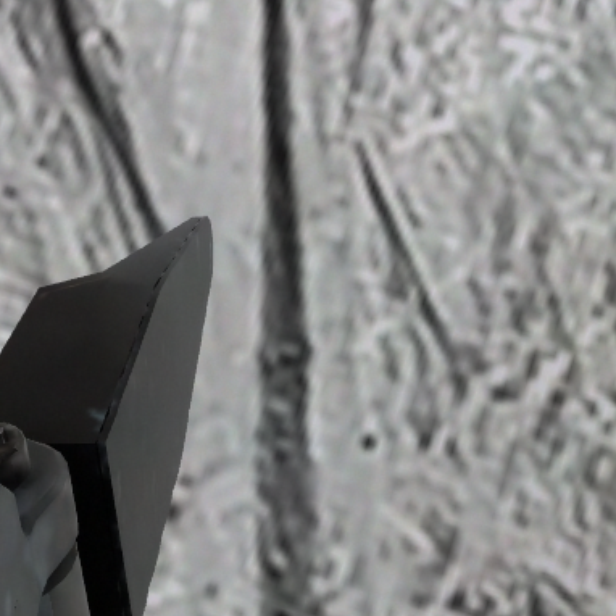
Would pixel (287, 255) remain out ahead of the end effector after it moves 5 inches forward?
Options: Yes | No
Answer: No
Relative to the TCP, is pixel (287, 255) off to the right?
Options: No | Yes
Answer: No
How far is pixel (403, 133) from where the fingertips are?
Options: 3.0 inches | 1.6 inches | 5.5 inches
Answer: 3.0 inches
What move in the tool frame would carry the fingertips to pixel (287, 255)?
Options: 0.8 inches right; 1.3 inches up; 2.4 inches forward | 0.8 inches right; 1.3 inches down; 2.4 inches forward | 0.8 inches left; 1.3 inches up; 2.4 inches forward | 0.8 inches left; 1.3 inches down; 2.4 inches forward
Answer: 0.8 inches left; 1.3 inches down; 2.4 inches forward
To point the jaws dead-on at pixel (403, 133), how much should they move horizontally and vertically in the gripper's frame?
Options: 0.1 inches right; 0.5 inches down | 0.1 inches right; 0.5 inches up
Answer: 0.1 inches right; 0.5 inches down
